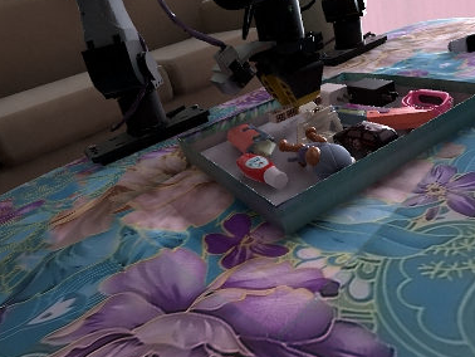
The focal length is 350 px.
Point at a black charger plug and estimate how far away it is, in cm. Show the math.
Pixel: (378, 98)
Opposite edges: (348, 92), (395, 92)
Size in pixels = 395 - 348 = 47 px
Actual size ≈ 6.4 cm
Depth = focal length * actual size / size in pixels = 350 * 6.4 / 47 = 47.7 cm
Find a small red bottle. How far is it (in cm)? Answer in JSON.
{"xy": [254, 170], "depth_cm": 36.2}
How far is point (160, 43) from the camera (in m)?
2.073
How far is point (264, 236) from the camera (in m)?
0.290
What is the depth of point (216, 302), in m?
0.233
